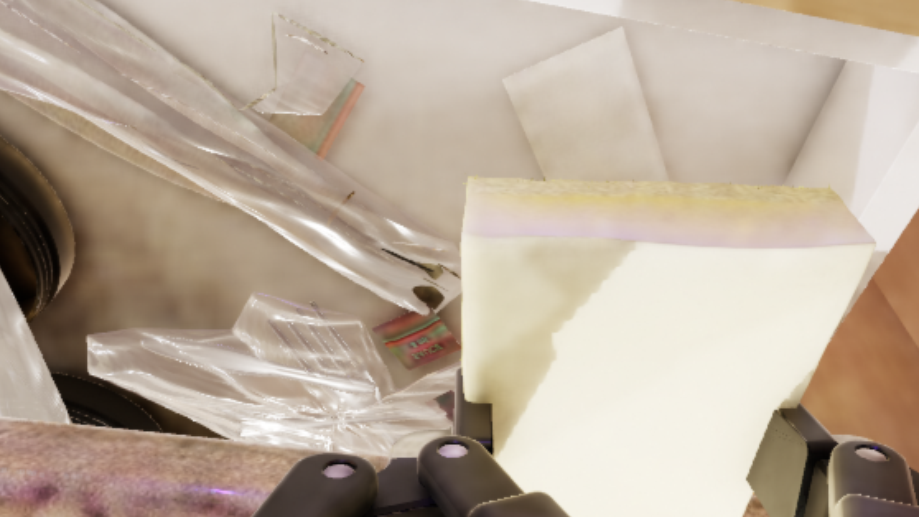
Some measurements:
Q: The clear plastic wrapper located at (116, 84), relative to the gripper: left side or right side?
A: left
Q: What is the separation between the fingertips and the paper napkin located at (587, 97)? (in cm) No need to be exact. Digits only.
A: 13
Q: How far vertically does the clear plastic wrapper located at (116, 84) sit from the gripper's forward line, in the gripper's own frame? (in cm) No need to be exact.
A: up by 7
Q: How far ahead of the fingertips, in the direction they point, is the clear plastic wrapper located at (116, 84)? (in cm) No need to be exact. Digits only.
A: 11
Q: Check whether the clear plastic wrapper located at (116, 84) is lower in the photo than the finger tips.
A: no
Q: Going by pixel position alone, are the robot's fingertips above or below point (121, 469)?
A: above
